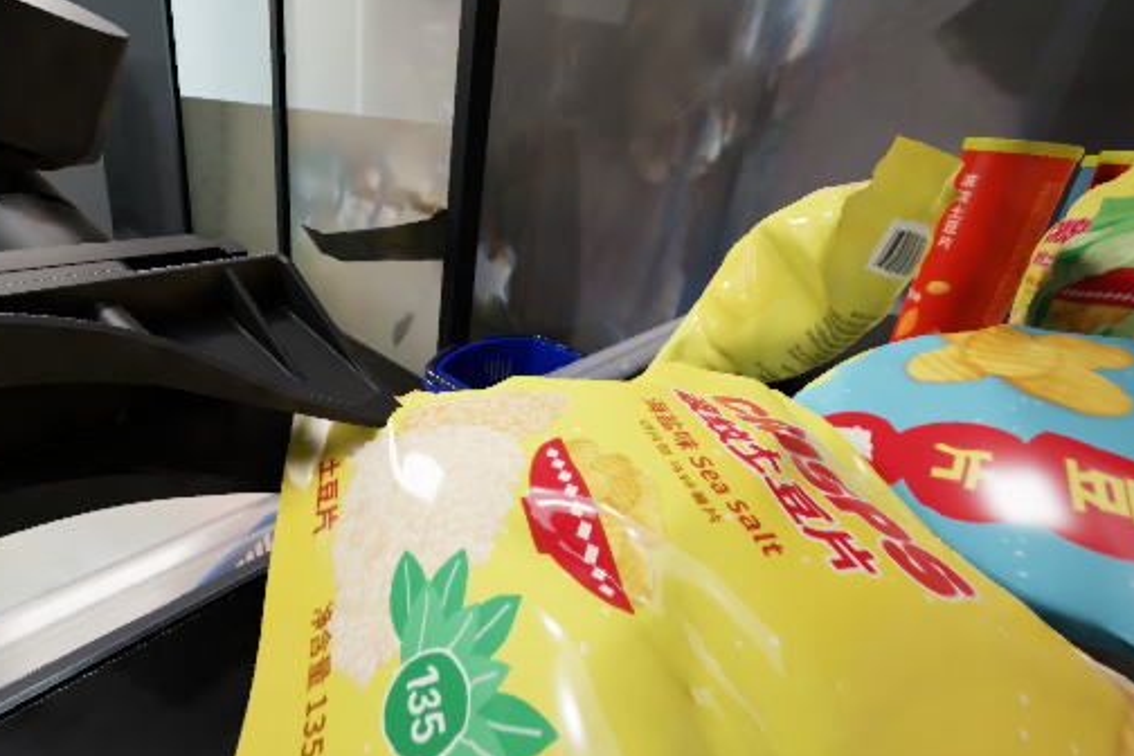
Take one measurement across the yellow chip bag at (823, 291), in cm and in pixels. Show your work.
Physical size ≈ 8.6 cm
Opposite edges: (765, 218), (860, 337)
Apparent size = √((860 − 765)² + (337 − 218)²) = 152 px
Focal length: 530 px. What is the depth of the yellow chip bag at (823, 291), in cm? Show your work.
Depth = focal length × physical size ÷ apparent size = 530 × 8.6 ÷ 152 = 30.0 cm
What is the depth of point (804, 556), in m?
0.118
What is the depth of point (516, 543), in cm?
12.8
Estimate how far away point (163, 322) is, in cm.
17.1
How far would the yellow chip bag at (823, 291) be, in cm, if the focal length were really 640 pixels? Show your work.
Depth = focal length × physical size ÷ apparent size = 640 × 8.6 ÷ 152 = 36.2 cm
